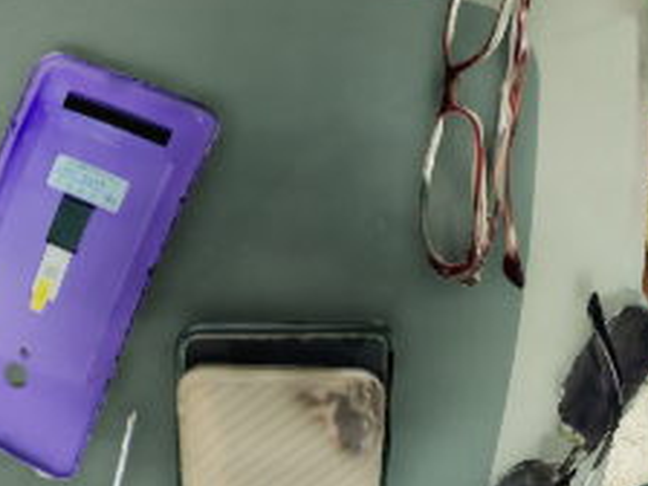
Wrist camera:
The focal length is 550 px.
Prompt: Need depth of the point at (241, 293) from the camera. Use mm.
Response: 188 mm

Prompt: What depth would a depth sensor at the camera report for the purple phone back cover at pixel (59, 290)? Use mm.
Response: 179 mm

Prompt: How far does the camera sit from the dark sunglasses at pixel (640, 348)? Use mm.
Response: 197 mm

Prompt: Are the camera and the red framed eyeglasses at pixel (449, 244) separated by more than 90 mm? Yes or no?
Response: yes

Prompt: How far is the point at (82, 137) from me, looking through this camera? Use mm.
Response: 179 mm

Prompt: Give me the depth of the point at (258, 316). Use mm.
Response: 188 mm

